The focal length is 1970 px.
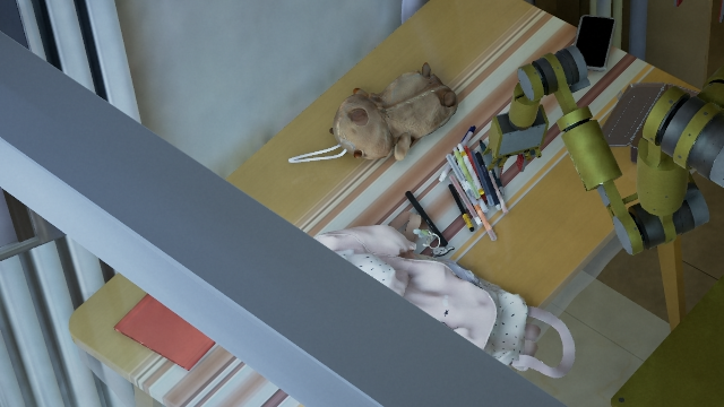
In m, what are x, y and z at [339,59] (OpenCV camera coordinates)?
(-0.045, -0.296, 4.045)

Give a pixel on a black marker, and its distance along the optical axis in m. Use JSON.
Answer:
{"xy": [412, 199], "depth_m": 3.692}

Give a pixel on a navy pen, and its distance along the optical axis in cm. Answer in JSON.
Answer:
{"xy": [497, 200], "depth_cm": 367.2}

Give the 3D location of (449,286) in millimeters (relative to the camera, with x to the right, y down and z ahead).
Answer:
(156, 148, 3497)

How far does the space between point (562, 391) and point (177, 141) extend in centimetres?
110.0

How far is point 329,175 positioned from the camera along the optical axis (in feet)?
12.35

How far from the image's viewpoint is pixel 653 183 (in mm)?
3104

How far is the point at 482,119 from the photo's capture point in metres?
3.84

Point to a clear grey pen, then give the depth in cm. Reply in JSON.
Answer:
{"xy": [459, 176], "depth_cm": 371.0}

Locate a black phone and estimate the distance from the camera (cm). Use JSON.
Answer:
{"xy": [597, 31], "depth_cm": 396.4}

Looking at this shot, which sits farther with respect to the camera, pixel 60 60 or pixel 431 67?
pixel 431 67

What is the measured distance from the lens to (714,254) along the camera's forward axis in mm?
4538

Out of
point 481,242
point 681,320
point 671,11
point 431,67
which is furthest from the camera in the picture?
point 671,11

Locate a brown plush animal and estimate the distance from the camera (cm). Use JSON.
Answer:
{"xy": [414, 113], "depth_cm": 378.7}

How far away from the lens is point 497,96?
3874 mm

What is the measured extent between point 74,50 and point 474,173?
850 millimetres

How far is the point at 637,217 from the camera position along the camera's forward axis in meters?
3.26

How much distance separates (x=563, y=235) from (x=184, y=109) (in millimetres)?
753

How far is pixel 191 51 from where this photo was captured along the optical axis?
3658 millimetres

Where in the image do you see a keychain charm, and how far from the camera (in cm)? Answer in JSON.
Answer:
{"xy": [441, 252], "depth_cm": 360.9}

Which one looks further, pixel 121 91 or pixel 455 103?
pixel 455 103

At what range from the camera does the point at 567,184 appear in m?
3.70

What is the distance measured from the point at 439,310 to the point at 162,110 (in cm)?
65.8
